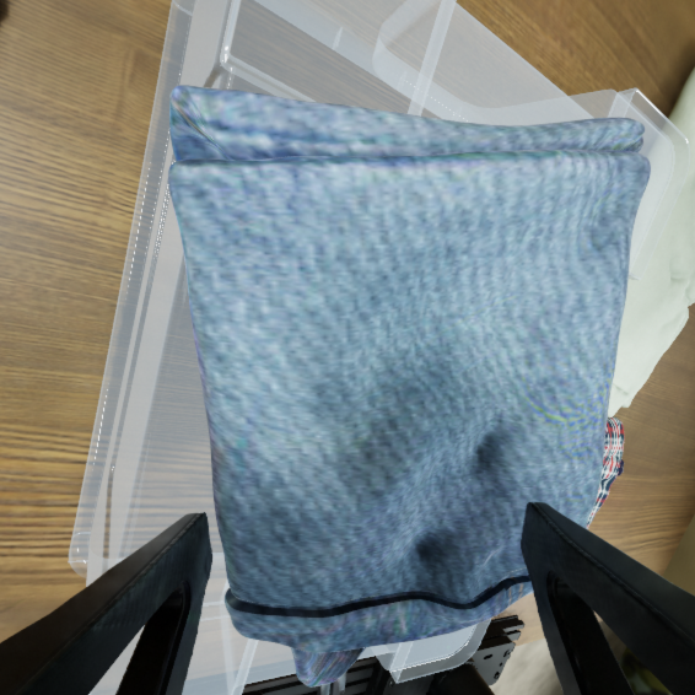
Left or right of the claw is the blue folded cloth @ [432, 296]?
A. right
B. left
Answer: A
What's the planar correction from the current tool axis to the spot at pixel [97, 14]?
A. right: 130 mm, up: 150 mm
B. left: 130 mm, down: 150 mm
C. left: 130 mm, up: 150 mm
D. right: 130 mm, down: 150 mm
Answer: C
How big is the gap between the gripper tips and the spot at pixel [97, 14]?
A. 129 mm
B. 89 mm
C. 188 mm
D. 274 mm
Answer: D
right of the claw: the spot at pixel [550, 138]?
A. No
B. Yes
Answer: B
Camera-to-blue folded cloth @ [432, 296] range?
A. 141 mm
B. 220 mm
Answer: A
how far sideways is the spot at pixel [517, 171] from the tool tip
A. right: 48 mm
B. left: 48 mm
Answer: A
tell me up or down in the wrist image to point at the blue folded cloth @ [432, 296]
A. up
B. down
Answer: A
